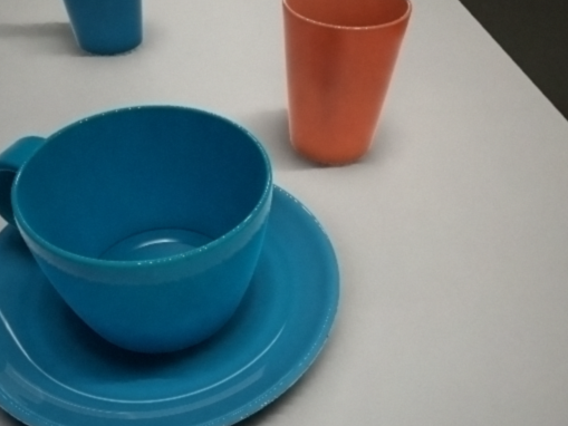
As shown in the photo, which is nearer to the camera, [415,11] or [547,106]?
[547,106]

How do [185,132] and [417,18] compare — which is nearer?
[185,132]

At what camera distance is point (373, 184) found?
0.200 m

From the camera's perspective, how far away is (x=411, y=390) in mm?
140

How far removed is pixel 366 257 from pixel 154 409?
0.078 m

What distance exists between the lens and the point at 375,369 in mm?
144

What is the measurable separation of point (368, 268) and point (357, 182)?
0.041 meters

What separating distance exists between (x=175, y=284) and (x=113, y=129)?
56 millimetres

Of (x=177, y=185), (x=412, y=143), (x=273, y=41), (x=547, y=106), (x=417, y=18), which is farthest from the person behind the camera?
(x=417, y=18)

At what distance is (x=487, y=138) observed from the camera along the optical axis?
22.4cm

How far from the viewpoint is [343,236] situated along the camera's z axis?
0.180 meters

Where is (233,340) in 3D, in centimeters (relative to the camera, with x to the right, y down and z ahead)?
(-1.3, 3.3, 14.4)

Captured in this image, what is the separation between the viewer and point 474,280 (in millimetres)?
168

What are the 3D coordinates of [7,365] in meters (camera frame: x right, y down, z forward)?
(-0.066, 0.037, 0.133)

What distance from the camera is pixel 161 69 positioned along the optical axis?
256 mm

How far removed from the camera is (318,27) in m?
0.170

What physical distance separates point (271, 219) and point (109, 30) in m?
0.137
